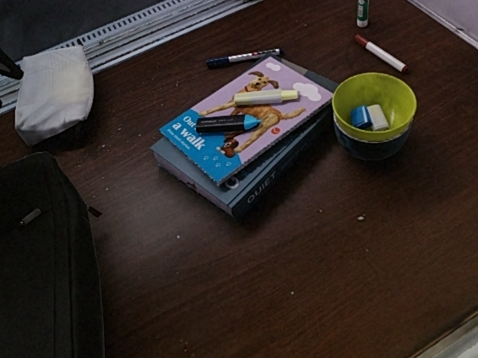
Input: Please work out how wide the white pouch is. [centimetres]
Output: 12.7 centimeters wide.
Input: How far off is the hardcover book at (171, 157) from the lime green bowl at (363, 90)? [centimetres]
Output: Straight line: 30.0 centimeters.
